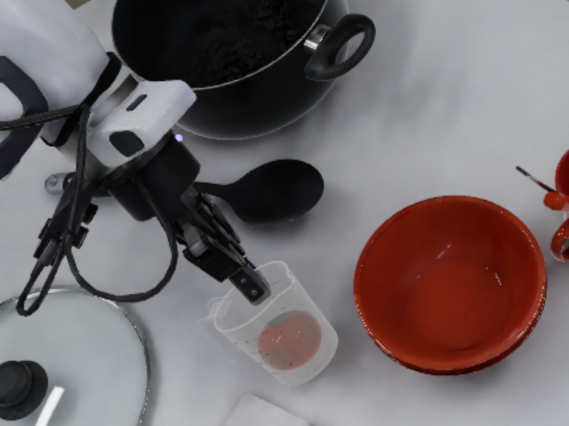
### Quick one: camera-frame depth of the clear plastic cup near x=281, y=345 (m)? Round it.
0.85 meters

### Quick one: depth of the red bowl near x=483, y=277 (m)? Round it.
0.89 meters

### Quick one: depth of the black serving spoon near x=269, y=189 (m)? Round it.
1.03 meters

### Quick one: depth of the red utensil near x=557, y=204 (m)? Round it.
0.75 meters

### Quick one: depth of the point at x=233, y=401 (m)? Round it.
0.92 meters

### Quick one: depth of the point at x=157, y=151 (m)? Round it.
0.83 meters

